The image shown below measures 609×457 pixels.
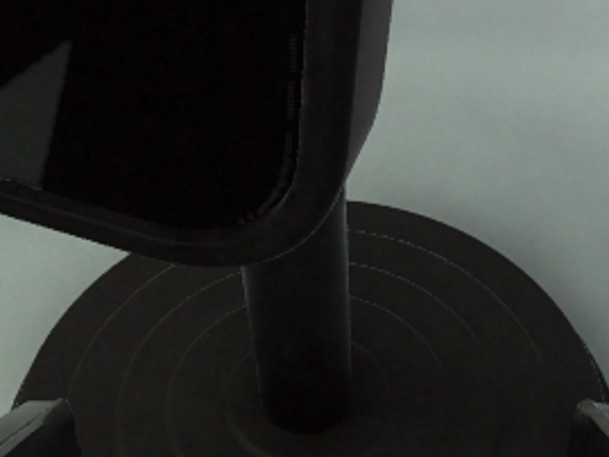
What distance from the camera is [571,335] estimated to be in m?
0.20

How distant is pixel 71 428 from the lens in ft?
0.48

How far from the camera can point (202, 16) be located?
0.236 ft

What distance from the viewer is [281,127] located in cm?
7.6

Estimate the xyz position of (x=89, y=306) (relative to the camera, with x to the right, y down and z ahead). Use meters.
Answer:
(-0.041, 0.015, 0.215)

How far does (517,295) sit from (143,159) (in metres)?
0.14

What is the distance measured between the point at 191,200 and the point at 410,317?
0.420 ft

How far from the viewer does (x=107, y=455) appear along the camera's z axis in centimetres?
19.1

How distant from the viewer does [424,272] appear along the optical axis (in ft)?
0.71

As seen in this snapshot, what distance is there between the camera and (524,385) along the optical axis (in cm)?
19.7

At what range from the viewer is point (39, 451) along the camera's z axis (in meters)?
0.13

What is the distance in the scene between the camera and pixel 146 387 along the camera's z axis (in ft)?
0.65

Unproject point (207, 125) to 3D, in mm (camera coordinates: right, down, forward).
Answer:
(-7, -7, 78)

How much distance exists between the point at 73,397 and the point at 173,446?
0.02m

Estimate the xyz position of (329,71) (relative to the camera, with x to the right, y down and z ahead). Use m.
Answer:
(0.002, -0.010, 0.070)

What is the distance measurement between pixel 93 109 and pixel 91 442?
0.402 feet

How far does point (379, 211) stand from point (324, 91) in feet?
0.52
